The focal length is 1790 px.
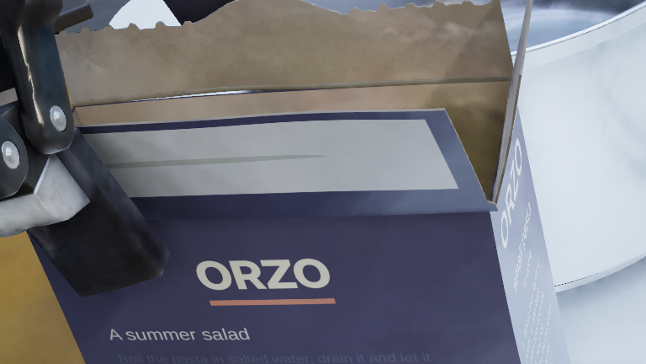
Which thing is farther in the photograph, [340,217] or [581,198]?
[581,198]

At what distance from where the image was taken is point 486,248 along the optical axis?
37.3 centimetres

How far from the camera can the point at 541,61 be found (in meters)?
0.455

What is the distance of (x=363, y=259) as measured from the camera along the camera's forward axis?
38.2 centimetres

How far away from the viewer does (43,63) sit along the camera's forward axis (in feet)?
1.122

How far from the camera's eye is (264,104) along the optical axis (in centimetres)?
41.8

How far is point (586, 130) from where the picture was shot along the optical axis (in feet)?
1.566

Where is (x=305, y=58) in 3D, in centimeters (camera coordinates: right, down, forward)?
(-0.4, -2.8, 40.8)

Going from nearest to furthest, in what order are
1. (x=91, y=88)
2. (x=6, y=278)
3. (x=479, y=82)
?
(x=479, y=82) → (x=91, y=88) → (x=6, y=278)

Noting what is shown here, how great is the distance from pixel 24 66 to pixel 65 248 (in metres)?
0.044

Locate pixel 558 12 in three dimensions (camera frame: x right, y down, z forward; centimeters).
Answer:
(8.2, -5.9, 62.3)

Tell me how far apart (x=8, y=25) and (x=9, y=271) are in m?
1.294

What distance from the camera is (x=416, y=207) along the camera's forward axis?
367 mm

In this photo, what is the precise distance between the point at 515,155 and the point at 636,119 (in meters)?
0.097

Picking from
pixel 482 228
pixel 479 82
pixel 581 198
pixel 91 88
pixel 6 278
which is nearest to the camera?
pixel 482 228

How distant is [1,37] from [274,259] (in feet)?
0.267

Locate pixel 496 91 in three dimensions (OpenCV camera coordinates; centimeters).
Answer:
(3.9, -2.0, 40.0)

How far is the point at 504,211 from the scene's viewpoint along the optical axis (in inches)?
15.02

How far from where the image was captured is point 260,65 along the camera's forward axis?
1.354 ft

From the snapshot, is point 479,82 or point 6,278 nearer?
point 479,82

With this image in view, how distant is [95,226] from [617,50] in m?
0.168

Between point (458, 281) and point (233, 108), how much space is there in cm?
7.5

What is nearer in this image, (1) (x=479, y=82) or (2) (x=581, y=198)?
(1) (x=479, y=82)
